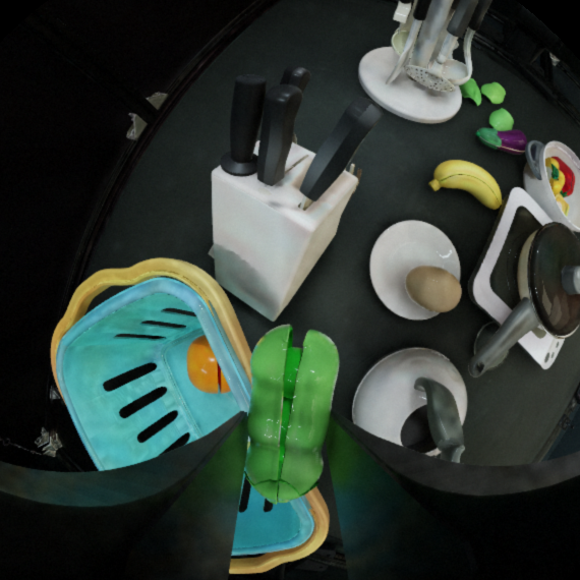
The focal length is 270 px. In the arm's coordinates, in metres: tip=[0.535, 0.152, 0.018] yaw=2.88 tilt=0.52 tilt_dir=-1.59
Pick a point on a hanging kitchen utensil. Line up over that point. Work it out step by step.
Hanging kitchen utensil: at (435, 73)
Going straight down, the gripper lands at: (286, 410)
Offset right in the image: about 0.139 m
Offset up in the image: about 0.274 m
Image right, in the arm's axes = (cos(yaw), sin(yaw)) = (cos(2.88), sin(2.88)) = (-0.966, 0.259)
Image up, in the arm's axes = (-sin(yaw), cos(yaw)) = (-0.259, -0.966)
Move = offset right * image right + offset up * image up = 0.139 * (-0.966, 0.259) + 0.274 * (-0.259, -0.966) = (-0.205, -0.229) m
New position = tip + move = (0.535, 0.152) + (-0.205, -0.229) = (0.330, -0.077) m
Distance to move = sqrt((-0.205)^2 + (-0.229)^2) = 0.307 m
Lined up to begin with (within 0.02 m)? 0.307 >= 0.02, so no
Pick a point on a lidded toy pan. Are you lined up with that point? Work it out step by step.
Lidded toy pan: at (551, 290)
Going straight down, the gripper lands at: (286, 410)
Offset right in the image: about 0.237 m
Offset up in the image: about 0.060 m
Image right, in the arm's axes = (cos(yaw), sin(yaw)) = (cos(2.88), sin(2.88)) = (-0.966, 0.259)
Image up, in the arm's axes = (-sin(yaw), cos(yaw)) = (-0.259, -0.966)
Move = offset right * image right + offset up * image up = 0.237 * (-0.966, 0.259) + 0.060 * (-0.259, -0.966) = (-0.244, 0.003) m
New position = tip + move = (0.535, 0.152) + (-0.244, 0.003) = (0.291, 0.155) m
Distance to move = sqrt((-0.244)^2 + 0.003^2) = 0.244 m
Lined up (within 0.02 m)? 0.244 >= 0.02, so no
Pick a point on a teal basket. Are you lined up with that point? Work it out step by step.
Teal basket: at (76, 339)
Going straight down, the gripper lands at: (286, 410)
Offset right in the image: about -0.176 m
Offset up in the image: about 0.018 m
Image right, in the arm's axes = (cos(yaw), sin(yaw)) = (cos(2.88), sin(2.88)) = (-0.966, 0.259)
Image up, in the arm's axes = (-sin(yaw), cos(yaw)) = (-0.259, -0.966)
Move = offset right * image right + offset up * image up = -0.176 * (-0.966, 0.259) + 0.018 * (-0.259, -0.966) = (0.165, -0.063) m
New position = tip + move = (0.535, 0.152) + (0.165, -0.063) = (0.700, 0.089) m
Distance to move = sqrt(0.165^2 + (-0.063)^2) = 0.177 m
Lined up (within 0.02 m)? 0.177 >= 0.02, so no
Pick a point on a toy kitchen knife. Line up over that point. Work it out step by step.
Toy kitchen knife: at (277, 98)
Going straight down, the gripper lands at: (286, 410)
Offset right in the image: about -0.002 m
Offset up in the image: about 0.137 m
Image right, in the arm's axes = (cos(yaw), sin(yaw)) = (cos(2.88), sin(2.88)) = (-0.966, 0.259)
Image up, in the arm's axes = (-sin(yaw), cos(yaw)) = (-0.259, -0.966)
Move = offset right * image right + offset up * image up = -0.002 * (-0.966, 0.259) + 0.137 * (-0.259, -0.966) = (-0.034, -0.133) m
New position = tip + move = (0.535, 0.152) + (-0.034, -0.133) = (0.501, 0.019) m
Distance to move = sqrt((-0.034)^2 + (-0.133)^2) = 0.137 m
Lined up to begin with (within 0.02 m)? 0.137 >= 0.02, so no
